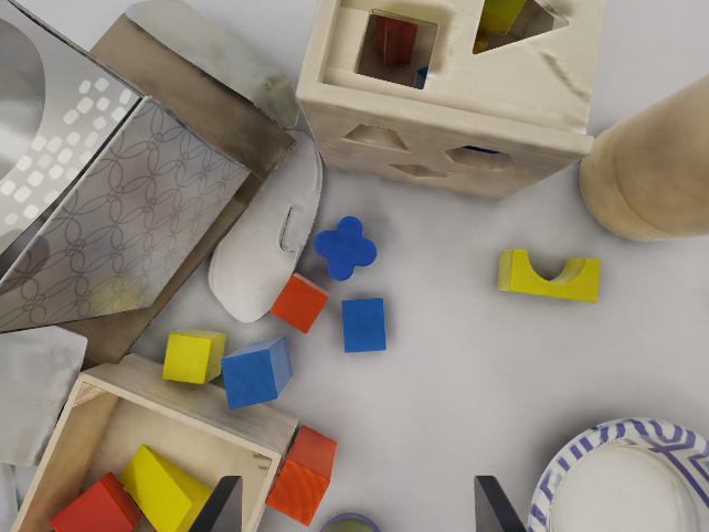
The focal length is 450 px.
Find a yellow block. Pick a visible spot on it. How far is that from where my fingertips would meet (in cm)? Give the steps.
Where the fingertips would meet: pixel (359, 498), depth: about 14.4 cm
Yellow block: pixel (198, 362), depth: about 29.9 cm
Ahead = object depth - fingertip depth = 29.9 - 14.4 = 15.5 cm
Right of the fingertips: about -11.0 cm
Down from the fingertips: about 0.7 cm
Straight-line distance = sqrt(ahead^2 + right^2 + down^2) = sqrt(15.5^2 + (-11.0)^2 + 0.7^2) = 19.0 cm
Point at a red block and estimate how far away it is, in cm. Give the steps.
Pixel: (303, 488)
Opposite edges: (282, 464), (327, 486)
Apparent span = sqrt((327 - 282)^2 + (486 - 464)^2) = 50 px
True span: about 2.9 cm
Distance = focal length * true span / apparent span = 450 * 2.9 / 50 = 26.1 cm
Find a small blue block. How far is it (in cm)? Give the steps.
Pixel: (371, 320)
Opposite edges: (362, 299), (365, 351)
Apparent span = sqrt((365 - 362)^2 + (351 - 299)^2) = 52 px
True span: about 3.6 cm
Distance = focal length * true span / apparent span = 450 * 3.6 / 52 = 31.2 cm
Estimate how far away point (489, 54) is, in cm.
22.0
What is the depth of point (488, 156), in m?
0.259
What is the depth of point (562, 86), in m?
0.217
